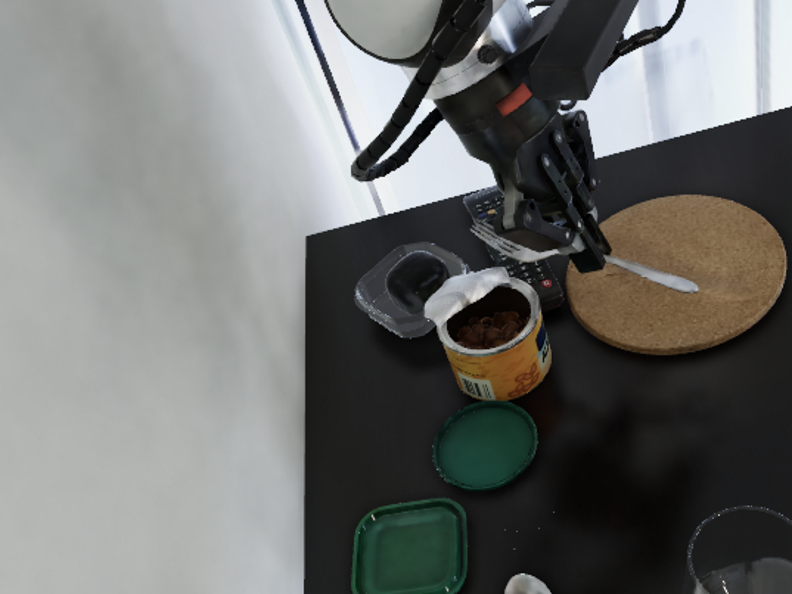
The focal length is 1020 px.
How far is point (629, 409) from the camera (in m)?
0.809
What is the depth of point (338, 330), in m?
0.951
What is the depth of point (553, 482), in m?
0.786
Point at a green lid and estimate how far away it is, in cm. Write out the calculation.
Position in the image: (488, 439)
Edge pixels: (436, 470), (533, 421)
Span in pixels = sqrt((533 - 436)**2 + (470 - 421)**2) = 109 px
Real span ~ 8.7 cm
Depth = focal length * real span / span in pixels = 1020 * 8.7 / 109 = 81.4 cm
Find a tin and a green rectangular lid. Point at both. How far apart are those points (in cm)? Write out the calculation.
Tin: pixel (452, 307), depth ~ 83.1 cm
Green rectangular lid: pixel (412, 557), depth ~ 77.5 cm
Offset across the image ~ 19.9 cm
Depth offset = 83.1 - 77.5 = 5.6 cm
Total distance = sqrt(offset across the image**2 + depth offset**2) = sqrt(19.9**2 + 5.6**2) = 20.7 cm
